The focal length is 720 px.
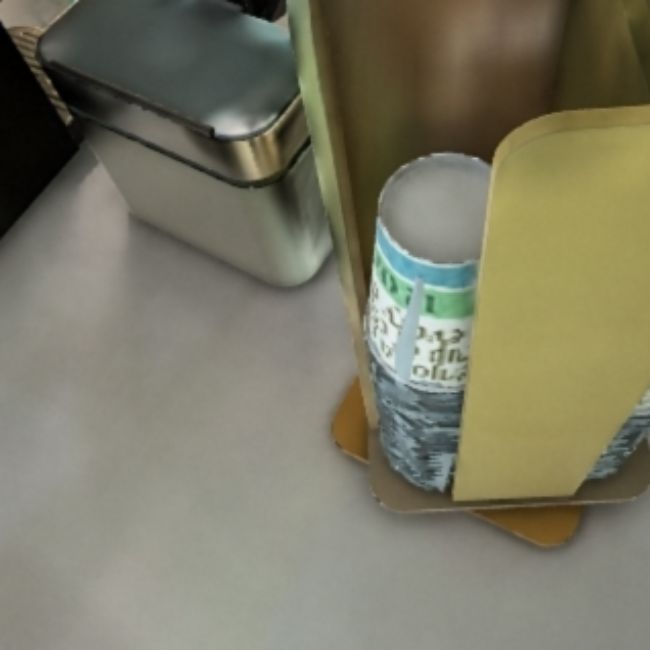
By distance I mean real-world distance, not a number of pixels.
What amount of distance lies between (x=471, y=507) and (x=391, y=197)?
33.2cm

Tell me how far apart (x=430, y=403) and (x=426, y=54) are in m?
0.193

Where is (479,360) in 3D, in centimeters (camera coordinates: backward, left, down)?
(-33.2, -7.2, 1.6)

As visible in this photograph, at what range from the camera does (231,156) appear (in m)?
0.538

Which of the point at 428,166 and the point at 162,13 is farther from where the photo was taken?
the point at 162,13

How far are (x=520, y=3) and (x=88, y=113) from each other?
1.463ft

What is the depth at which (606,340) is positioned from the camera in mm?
313

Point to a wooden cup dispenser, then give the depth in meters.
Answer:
(536,37), 0.289 meters

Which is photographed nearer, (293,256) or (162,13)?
(162,13)

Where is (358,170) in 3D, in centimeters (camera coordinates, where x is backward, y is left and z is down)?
(-36.9, -1.8, -8.1)

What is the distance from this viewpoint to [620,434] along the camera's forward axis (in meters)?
0.462

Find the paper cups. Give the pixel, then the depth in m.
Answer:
[424, 418], 0.430 m

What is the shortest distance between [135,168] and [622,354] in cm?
48.5

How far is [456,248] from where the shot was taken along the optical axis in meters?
0.306

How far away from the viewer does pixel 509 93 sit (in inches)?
12.51

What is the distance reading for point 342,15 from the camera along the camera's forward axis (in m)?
0.281

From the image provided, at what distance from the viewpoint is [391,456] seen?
0.568 metres

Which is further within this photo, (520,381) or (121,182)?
(121,182)

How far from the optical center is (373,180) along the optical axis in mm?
377

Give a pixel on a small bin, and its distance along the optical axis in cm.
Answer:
[164, 78], 56.1 cm
